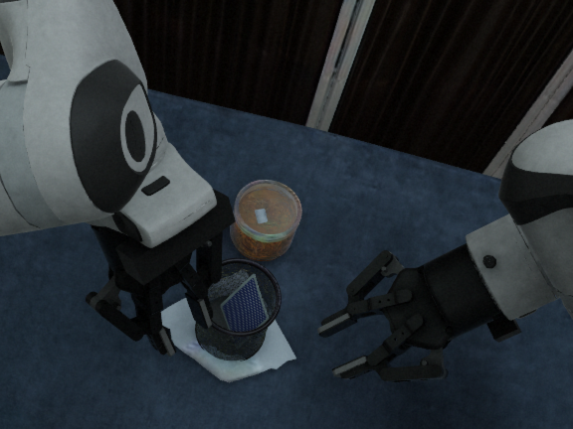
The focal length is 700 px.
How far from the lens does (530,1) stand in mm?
1116

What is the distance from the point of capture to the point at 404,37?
3.661ft

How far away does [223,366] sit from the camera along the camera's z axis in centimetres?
78.1

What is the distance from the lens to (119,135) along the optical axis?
0.41m

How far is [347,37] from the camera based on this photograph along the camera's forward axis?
108.4cm

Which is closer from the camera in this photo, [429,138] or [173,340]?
[173,340]

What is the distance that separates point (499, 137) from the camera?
1.48m

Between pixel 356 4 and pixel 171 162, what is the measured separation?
0.59 metres

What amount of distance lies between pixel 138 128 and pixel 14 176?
0.272 feet

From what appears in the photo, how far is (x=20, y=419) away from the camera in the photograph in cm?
72.5

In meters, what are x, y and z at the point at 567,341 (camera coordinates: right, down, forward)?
(0.357, 0.161, 0.881)

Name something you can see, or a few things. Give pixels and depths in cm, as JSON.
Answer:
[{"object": "white paper napkin", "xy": [274, 353], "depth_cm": 80.4}, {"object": "round clear container", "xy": [275, 251], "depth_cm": 84.5}]

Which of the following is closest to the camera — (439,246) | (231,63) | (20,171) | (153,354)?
(20,171)

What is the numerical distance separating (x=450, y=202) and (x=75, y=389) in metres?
0.54

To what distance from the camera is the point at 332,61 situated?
1132mm

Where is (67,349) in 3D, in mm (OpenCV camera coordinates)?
(-241, 148, 770)

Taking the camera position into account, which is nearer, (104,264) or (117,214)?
(117,214)

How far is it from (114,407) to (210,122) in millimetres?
402
